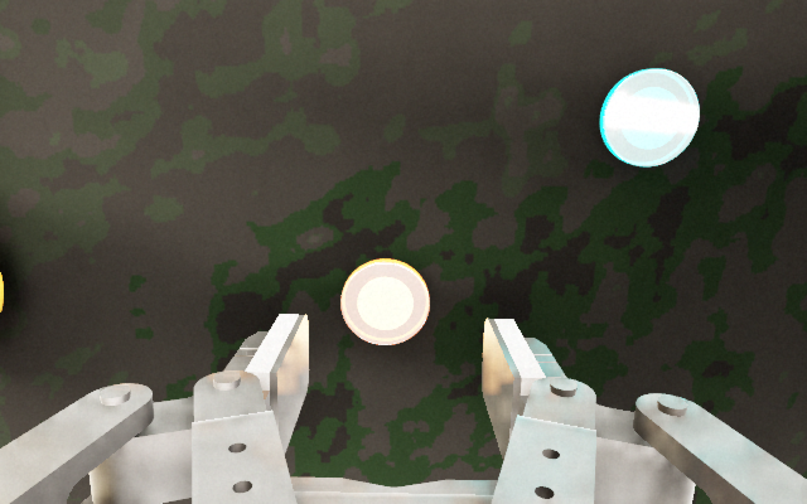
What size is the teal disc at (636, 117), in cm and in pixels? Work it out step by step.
True size ≈ 3.0 cm
Edge pixels: (600, 117), (699, 117)
Size in pixels = 699 − 600 = 99 px
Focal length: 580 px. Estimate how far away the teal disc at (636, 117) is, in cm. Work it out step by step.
Depth = focal length × true size ÷ size in pixels = 580 × 3.0 ÷ 99 = 17.6 cm
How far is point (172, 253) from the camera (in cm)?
19.2
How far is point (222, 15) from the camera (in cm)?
17.4
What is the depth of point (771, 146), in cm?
18.4
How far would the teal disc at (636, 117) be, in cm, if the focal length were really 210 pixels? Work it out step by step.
Depth = focal length × true size ÷ size in pixels = 210 × 3.0 ÷ 99 = 6.4 cm
